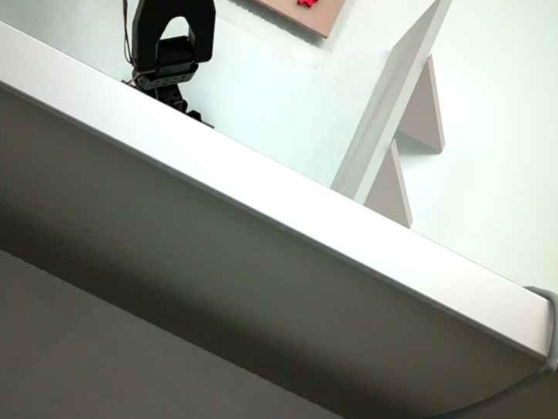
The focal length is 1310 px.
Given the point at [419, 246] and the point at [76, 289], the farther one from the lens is the point at [76, 289].
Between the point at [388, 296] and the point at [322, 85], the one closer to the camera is the point at [388, 296].
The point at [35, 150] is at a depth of 99.9 centimetres.
